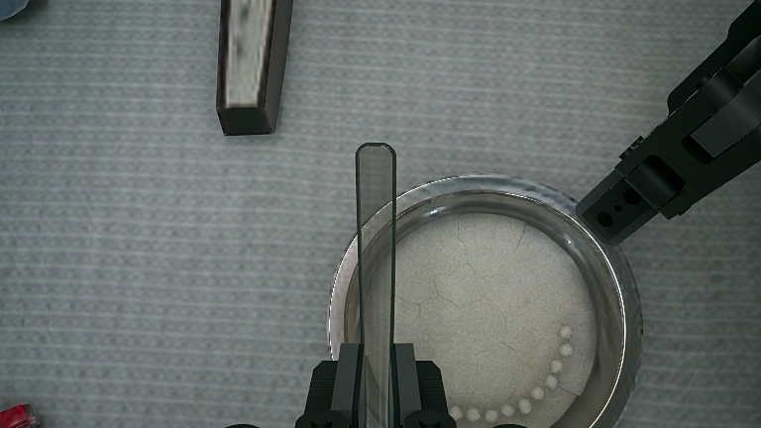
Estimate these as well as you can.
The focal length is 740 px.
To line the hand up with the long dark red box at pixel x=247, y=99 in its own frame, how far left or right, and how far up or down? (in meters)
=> Left by 0.062 meters, up by 0.054 meters
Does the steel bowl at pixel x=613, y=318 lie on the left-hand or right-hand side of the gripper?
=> Right
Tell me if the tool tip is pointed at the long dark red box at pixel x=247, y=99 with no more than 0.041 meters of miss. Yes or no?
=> No
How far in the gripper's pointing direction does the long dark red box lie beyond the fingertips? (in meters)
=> 0.169 meters
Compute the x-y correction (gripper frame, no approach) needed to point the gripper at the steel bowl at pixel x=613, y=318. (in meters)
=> Right by 0.105 meters, down by 0.036 meters
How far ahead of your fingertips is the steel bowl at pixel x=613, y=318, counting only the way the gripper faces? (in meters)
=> 0.117 meters
